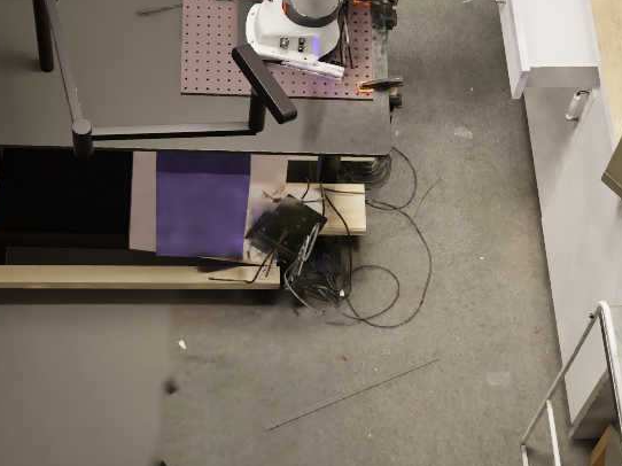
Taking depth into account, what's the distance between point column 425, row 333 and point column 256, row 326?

0.46 m

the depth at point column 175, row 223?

4.23 m

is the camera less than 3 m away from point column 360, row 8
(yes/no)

no

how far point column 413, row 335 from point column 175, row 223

0.75 m

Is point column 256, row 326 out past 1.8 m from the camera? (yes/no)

yes

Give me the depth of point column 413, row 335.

4.51 m

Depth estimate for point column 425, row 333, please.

4.52 m

